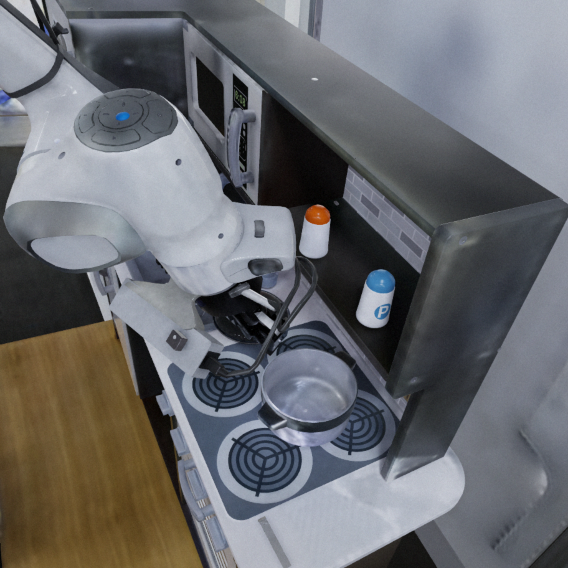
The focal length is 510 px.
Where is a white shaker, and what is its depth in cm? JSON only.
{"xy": [377, 306], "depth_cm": 50.3}
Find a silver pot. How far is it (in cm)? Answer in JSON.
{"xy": [306, 387], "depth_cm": 72.2}
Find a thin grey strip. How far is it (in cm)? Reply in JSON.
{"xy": [278, 547], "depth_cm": 55.5}
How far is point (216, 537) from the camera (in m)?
0.612
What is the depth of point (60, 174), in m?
0.379
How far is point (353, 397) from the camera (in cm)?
64.7
